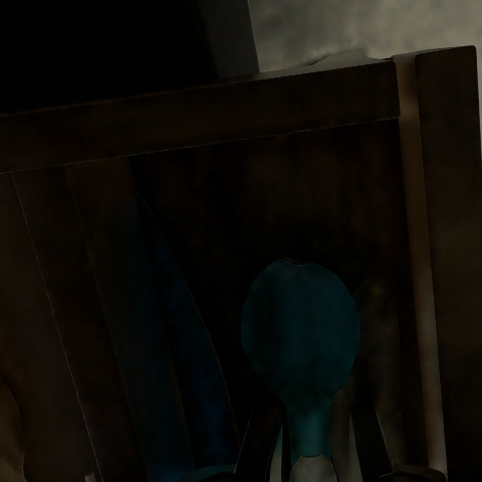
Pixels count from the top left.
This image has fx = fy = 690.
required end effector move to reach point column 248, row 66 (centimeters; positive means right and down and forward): -1.7, -9.3, +2.5
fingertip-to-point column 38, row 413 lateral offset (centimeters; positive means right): -7.2
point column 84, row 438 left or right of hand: left
